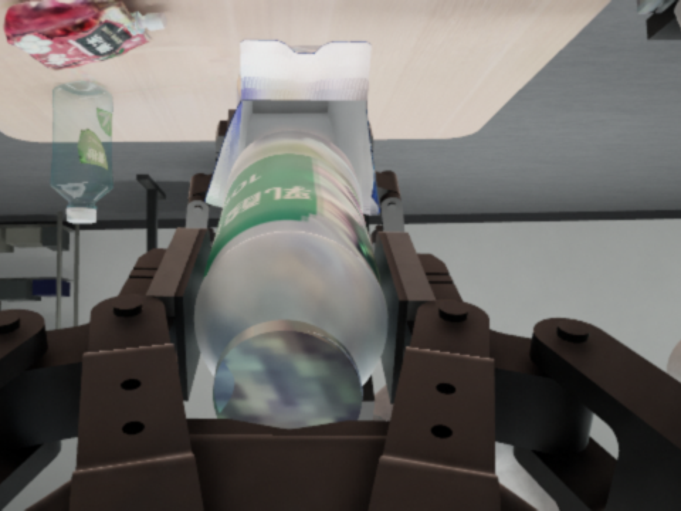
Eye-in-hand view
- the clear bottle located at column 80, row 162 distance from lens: 78 centimeters.
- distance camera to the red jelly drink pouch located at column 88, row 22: 59 centimeters.
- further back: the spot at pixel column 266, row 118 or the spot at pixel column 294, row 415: The spot at pixel column 266, row 118.
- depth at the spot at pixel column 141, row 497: 7 centimeters.
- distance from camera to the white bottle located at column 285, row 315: 12 centimeters.
